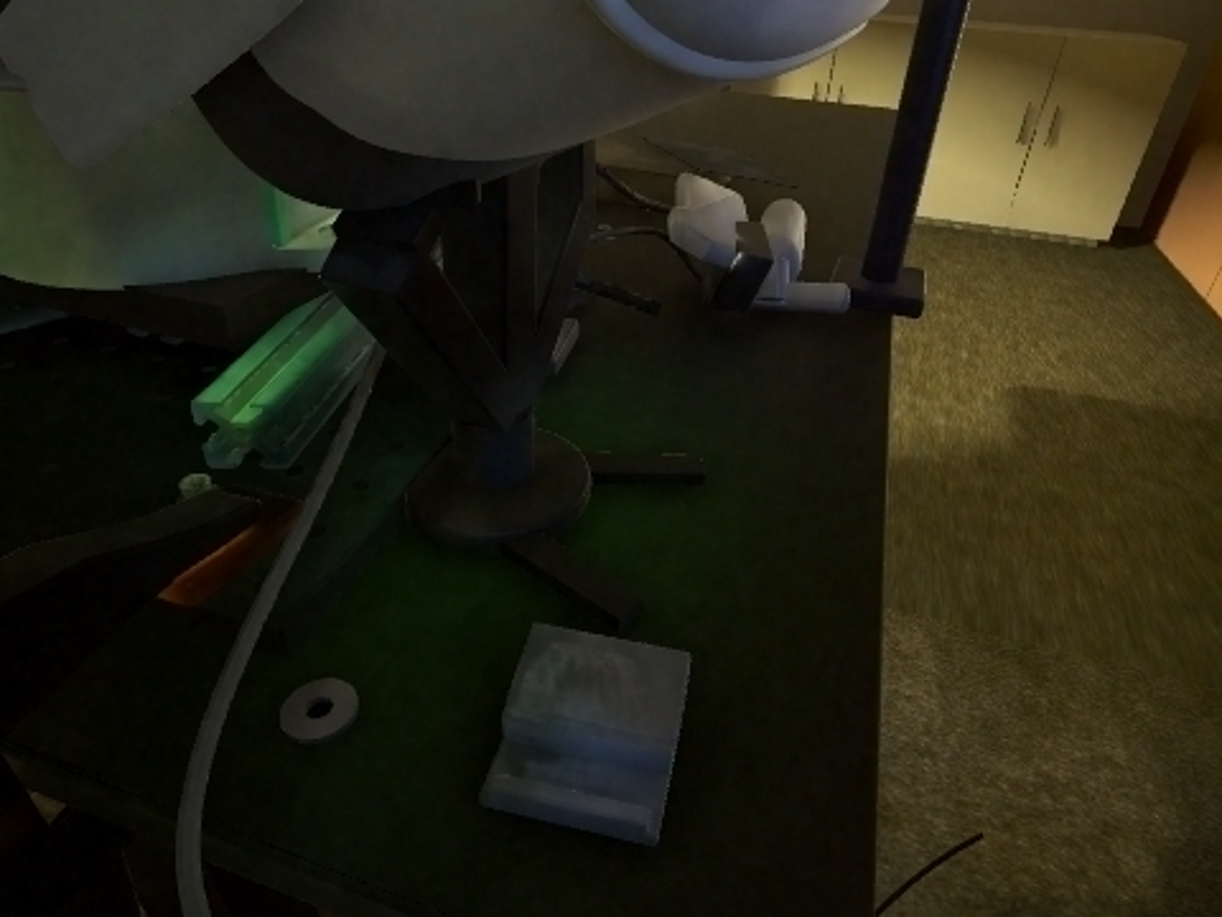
Prompt: gripper aperture needed for the grey stepped block? Give it in cm.
Response: 4.3 cm.

Prompt: Nearer to camera: the white rounded blocks, or the black stand?
Response: The black stand.

Prompt: Depth estimate for the washer, please. Give it in cm.
Response: 19.8 cm.

Prompt: Find the distance between the grey stepped block and the camera. Give it in cm.
Response: 18.2 cm.

